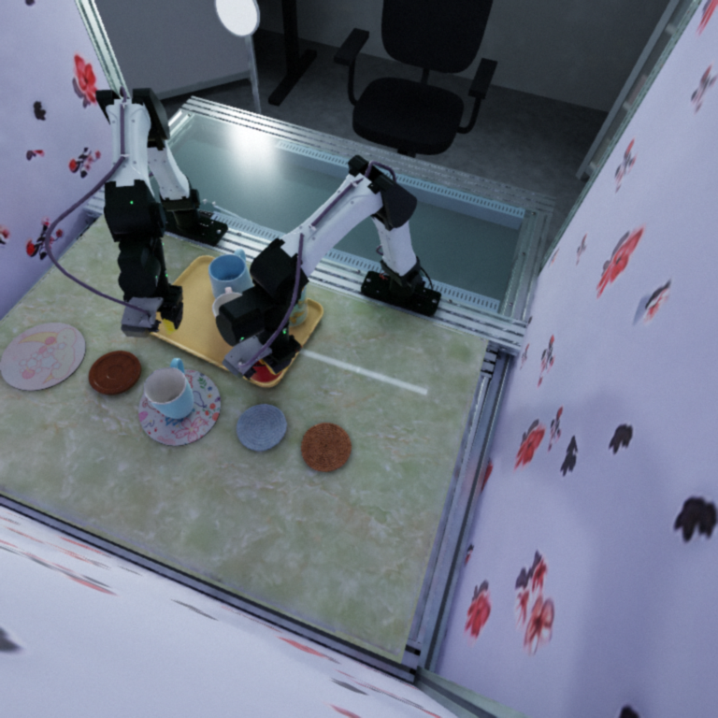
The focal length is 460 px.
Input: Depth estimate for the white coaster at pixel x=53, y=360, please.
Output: It's 104.0 cm away.
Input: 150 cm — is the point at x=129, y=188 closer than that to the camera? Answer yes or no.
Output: Yes.
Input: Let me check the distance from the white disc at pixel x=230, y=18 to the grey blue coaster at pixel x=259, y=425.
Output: ~139.1 cm
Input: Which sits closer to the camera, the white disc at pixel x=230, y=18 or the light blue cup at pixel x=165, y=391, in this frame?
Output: I'd say the light blue cup.
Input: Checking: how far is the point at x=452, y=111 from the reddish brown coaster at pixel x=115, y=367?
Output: I get 187.4 cm.
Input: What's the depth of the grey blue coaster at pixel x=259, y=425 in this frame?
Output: That's 98.5 cm.
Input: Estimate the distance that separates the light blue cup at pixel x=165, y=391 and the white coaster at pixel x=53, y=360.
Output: Somewhere around 29.0 cm.
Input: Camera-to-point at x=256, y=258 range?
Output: Close to 73.4 cm.
